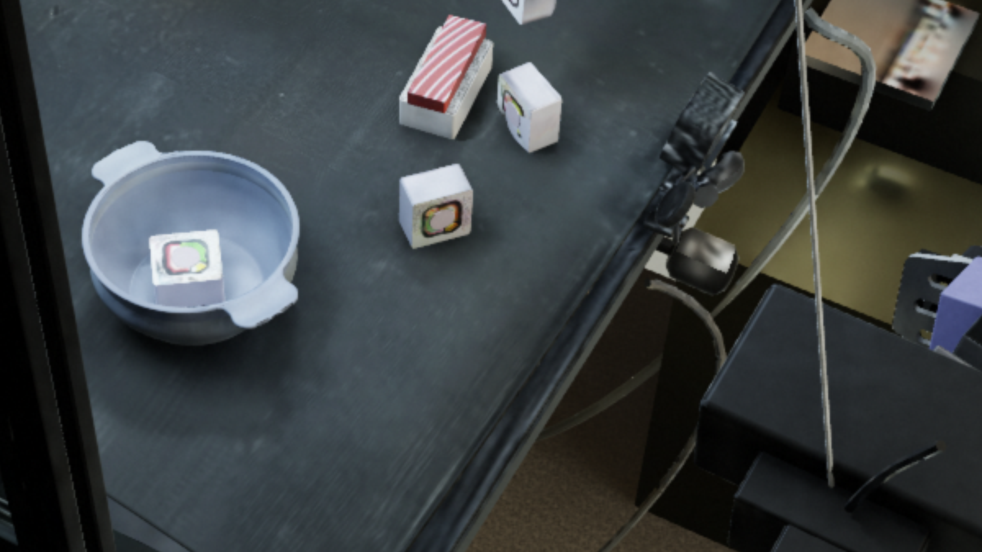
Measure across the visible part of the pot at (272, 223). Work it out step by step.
True size ≈ 12.0 cm
Edges: (81, 231), (295, 263)
Apparent size = √((295 - 81)² + (263 - 231)²) = 216 px
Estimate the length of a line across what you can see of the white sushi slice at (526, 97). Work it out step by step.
True size ≈ 5.1 cm
Edges: (512, 69), (550, 144)
Apparent size = √((550 - 512)² + (144 - 69)²) = 84 px
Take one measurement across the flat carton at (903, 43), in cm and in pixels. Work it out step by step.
True size ≈ 11.7 cm
Edges: (823, 13), (955, 62)
Apparent size = √((955 - 823)² + (62 - 13)²) = 141 px
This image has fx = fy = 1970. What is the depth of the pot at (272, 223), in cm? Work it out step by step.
Distance from the camera = focal length · true size / apparent size = 1970 · 12.0 / 216 = 109.4 cm
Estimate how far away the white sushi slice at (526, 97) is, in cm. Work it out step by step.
Distance from the camera = focal length · true size / apparent size = 1970 · 5.1 / 84 = 119.6 cm
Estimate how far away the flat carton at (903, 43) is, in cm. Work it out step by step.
Distance from the camera = focal length · true size / apparent size = 1970 · 11.7 / 141 = 163.5 cm
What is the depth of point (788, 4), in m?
1.303
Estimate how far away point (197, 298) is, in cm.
111.2
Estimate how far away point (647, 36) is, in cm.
127.7
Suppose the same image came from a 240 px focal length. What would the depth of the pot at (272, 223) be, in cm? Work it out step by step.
Distance from the camera = focal length · true size / apparent size = 240 · 12.0 / 216 = 13.3 cm
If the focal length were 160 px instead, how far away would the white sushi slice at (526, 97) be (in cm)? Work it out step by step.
Distance from the camera = focal length · true size / apparent size = 160 · 5.1 / 84 = 9.7 cm
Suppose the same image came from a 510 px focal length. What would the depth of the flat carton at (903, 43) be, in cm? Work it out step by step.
Distance from the camera = focal length · true size / apparent size = 510 · 11.7 / 141 = 42.3 cm
